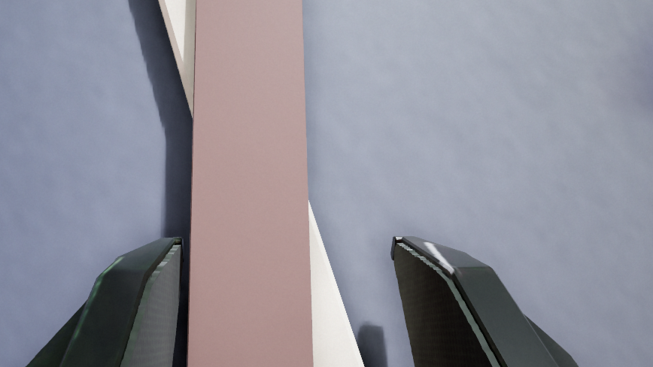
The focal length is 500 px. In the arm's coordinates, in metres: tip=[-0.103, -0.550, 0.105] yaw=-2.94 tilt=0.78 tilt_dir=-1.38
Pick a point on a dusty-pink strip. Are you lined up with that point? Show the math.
Dusty-pink strip: at (242, 4)
Spot straight below the gripper: (287, 257)
Gap right in the image ~ -0.012 m
Gap up in the image ~ 0.056 m
Image right, in the arm's axes = (cos(yaw), sin(yaw)) = (cos(-2.94), sin(-2.94)) = (-0.980, -0.200)
Image up, in the arm's axes = (-sin(yaw), cos(yaw)) = (0.200, -0.980)
Move = gap right * image right + gap up * image up = -0.012 * (-0.980, -0.200) + 0.056 * (0.200, -0.980) = (0.023, -0.052) m
Goal = tip + move = (-0.103, -0.550) + (0.023, -0.052) = (-0.080, -0.602) m
Distance to move = sqrt(0.023**2 + (-0.052)**2) = 0.057 m
Lined up (within 0.02 m)? 0.057 >= 0.02, so no
